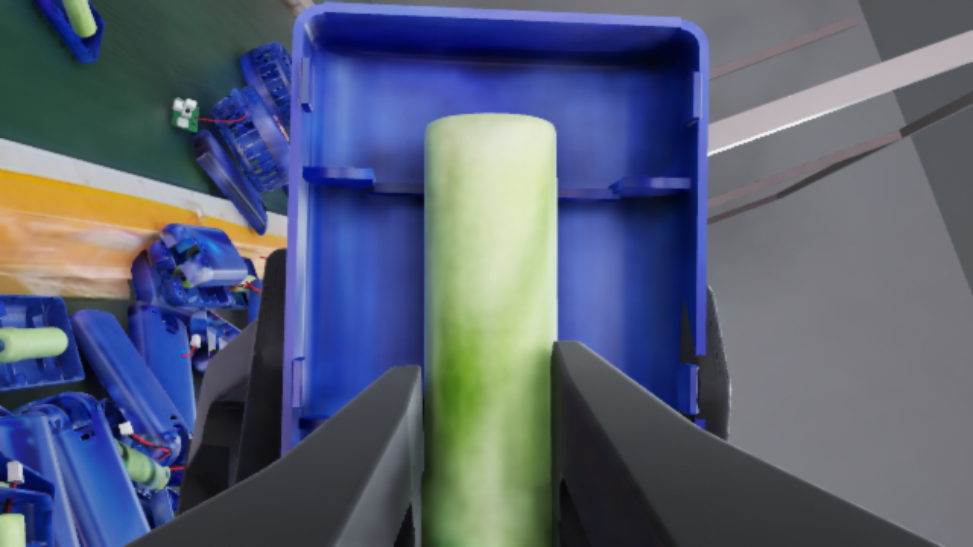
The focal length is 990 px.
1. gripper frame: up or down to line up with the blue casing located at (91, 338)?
In the end effector's frame, pointing straight at the blue casing located at (91, 338) requires the gripper to move down.
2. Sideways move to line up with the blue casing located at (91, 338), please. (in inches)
For the blue casing located at (91, 338): 7.8 inches to the left.
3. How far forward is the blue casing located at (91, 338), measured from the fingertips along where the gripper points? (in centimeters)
33.9 centimeters along the approach axis.
